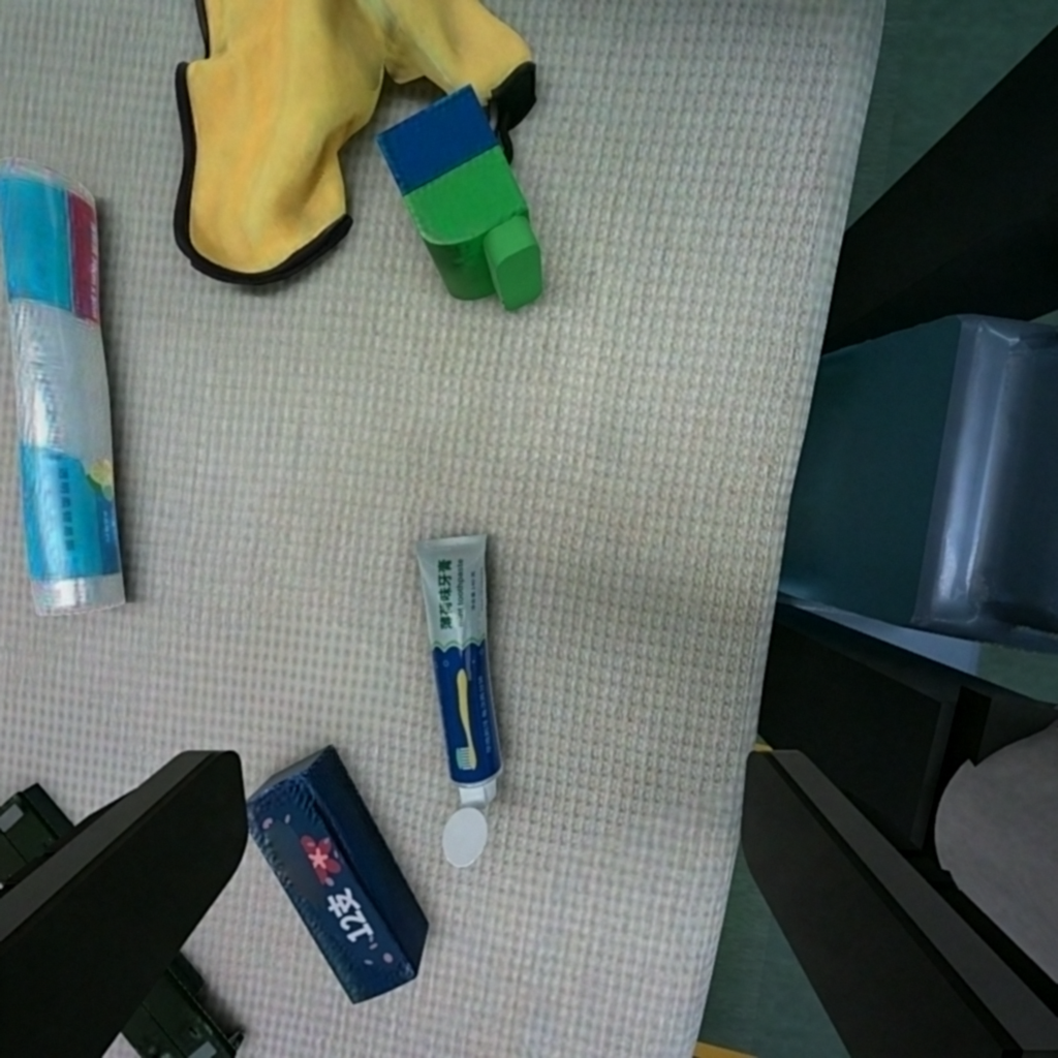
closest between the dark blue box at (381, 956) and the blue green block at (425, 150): blue green block
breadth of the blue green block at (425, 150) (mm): 38
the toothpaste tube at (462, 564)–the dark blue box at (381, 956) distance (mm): 276
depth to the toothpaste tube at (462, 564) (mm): 289
